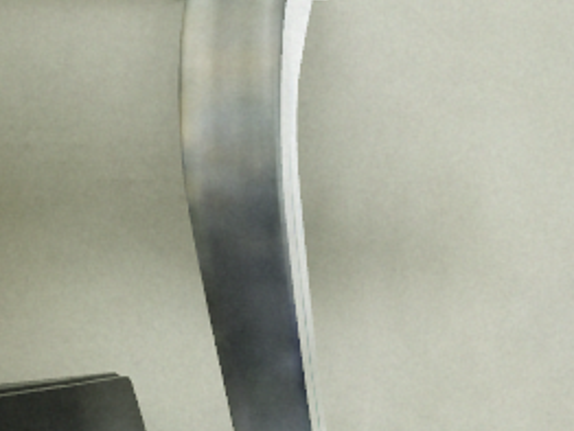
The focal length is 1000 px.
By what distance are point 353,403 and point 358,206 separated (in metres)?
0.036

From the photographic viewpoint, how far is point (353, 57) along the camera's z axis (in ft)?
0.379

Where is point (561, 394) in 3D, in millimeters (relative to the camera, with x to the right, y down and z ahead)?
(41, 27, 144)

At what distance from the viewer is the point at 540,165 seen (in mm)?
121

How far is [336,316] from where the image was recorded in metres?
0.139

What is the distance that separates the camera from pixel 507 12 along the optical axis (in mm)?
110

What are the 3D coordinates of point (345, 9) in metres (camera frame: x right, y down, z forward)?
(0.007, -0.022, 0.112)

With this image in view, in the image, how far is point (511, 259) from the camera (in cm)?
13.0

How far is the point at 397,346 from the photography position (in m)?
0.141

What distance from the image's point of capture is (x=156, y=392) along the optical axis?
15.1 centimetres

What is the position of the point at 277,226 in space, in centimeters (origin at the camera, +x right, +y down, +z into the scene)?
(-0.1, 0.1, 9.2)

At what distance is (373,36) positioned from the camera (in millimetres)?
114

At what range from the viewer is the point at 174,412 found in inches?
6.05
